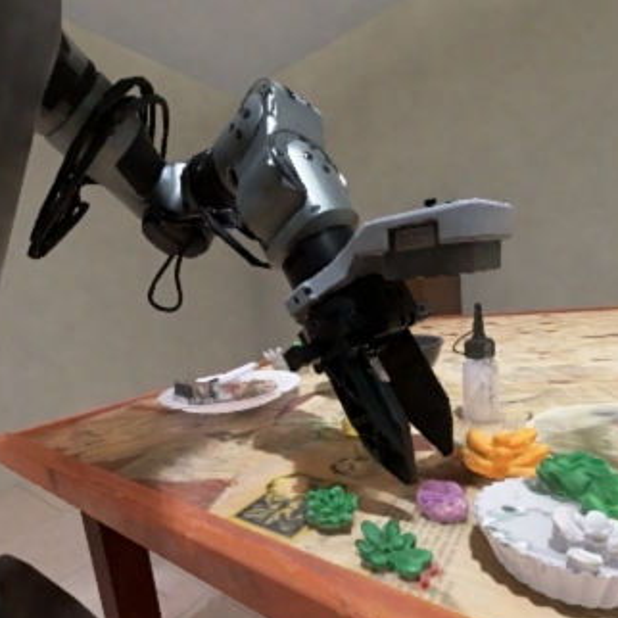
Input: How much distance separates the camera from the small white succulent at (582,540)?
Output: 0.133 metres.
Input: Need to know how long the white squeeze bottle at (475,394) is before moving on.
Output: 0.053 metres.
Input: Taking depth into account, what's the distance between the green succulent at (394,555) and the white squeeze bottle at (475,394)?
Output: 0.193 metres.
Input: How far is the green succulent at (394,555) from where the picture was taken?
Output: 0.168 metres.
